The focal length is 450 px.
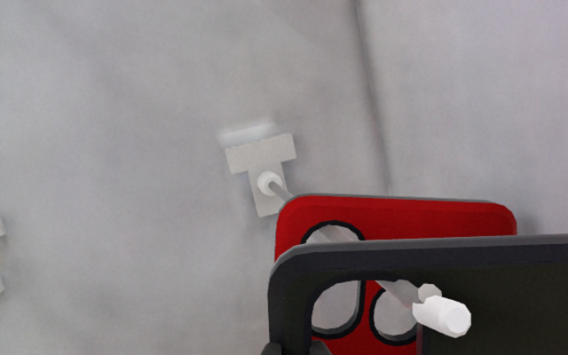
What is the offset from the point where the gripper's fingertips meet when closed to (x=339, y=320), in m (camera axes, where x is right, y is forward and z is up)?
(0.030, 0.158, -0.041)

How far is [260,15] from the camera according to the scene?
0.226m

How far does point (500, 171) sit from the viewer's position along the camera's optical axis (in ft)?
0.537

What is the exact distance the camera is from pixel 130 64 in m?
0.214

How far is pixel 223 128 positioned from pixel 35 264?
111 mm

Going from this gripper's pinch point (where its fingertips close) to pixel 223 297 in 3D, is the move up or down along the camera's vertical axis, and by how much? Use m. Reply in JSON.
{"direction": "down", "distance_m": 0.022}

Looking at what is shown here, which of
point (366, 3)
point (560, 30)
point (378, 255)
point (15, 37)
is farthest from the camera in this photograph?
point (366, 3)

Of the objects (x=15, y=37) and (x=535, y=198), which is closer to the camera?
(x=535, y=198)

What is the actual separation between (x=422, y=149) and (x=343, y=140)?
0.048 m

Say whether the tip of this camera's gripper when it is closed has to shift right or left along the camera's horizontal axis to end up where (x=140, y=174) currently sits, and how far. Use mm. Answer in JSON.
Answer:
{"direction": "left", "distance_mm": 73}

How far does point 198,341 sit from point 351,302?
0.089 metres

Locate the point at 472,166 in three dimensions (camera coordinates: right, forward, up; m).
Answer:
(0.075, 0.178, 0.004)

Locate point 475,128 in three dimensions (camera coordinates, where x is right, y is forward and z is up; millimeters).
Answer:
(73, 171, 19)

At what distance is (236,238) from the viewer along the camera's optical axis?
23.9cm

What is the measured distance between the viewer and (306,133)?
240 millimetres

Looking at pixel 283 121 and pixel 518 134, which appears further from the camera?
pixel 283 121

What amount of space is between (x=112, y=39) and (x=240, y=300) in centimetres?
14.7

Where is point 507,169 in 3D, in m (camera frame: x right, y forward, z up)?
(0.080, 0.160, 0.003)

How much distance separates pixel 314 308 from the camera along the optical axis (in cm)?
25.6

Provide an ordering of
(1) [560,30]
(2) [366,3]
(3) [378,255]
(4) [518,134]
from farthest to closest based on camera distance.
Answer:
(2) [366,3] > (4) [518,134] > (1) [560,30] > (3) [378,255]

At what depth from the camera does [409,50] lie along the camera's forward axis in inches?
7.87

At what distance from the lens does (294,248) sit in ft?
0.319

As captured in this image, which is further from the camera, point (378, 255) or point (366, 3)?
point (366, 3)

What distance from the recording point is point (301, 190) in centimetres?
24.4

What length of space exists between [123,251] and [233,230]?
0.056m

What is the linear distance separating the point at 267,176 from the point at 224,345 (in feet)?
0.323

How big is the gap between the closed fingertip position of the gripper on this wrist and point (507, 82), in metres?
0.113
